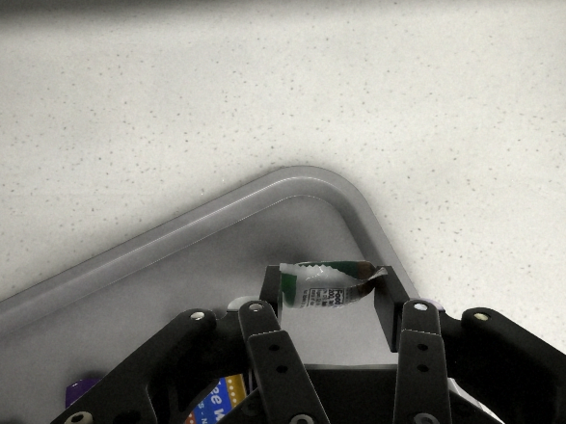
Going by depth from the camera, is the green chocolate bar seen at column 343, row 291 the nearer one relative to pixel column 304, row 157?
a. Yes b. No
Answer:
a.
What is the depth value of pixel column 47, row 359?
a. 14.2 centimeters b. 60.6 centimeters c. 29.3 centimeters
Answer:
c.
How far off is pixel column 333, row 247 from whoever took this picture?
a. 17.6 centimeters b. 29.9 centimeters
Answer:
b.
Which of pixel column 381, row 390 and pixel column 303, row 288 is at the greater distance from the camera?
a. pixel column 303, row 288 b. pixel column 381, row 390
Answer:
a.
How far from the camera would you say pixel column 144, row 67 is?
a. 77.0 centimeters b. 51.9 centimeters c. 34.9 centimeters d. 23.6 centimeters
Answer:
c.
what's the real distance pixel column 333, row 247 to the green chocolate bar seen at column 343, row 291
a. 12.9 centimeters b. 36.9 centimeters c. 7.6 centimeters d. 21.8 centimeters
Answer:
a.
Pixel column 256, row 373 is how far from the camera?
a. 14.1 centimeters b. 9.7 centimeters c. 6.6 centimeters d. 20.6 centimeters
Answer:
b.
